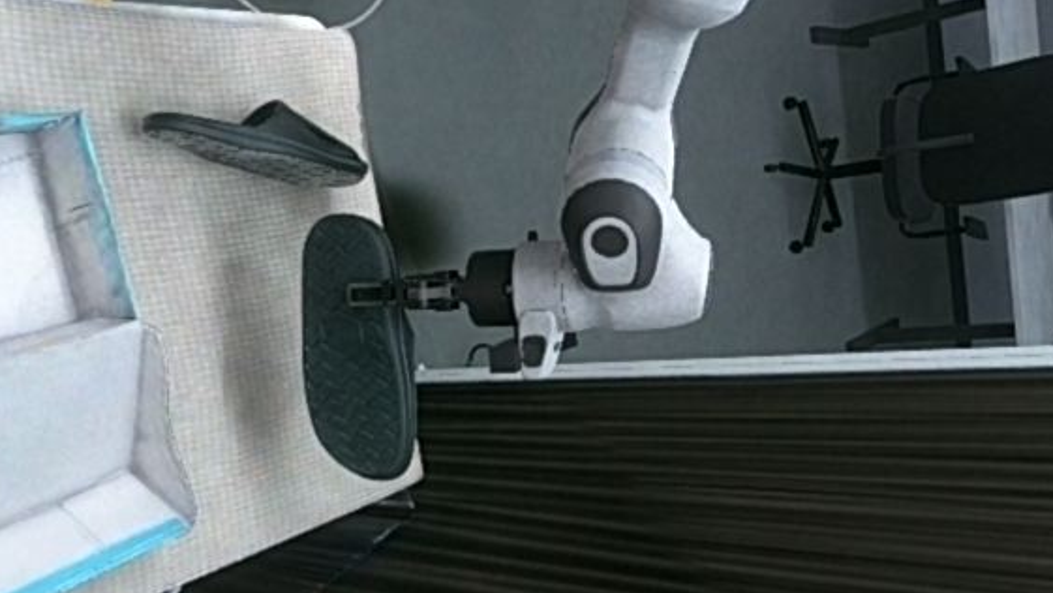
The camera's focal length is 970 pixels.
[INFO] width of the dark green slide @ column 368, row 398 in scene: 115 mm.
[INFO] the dark green slide @ column 368, row 398 actual length: 265 mm.
[INFO] the dark green slide @ column 368, row 398 camera depth: 983 mm.
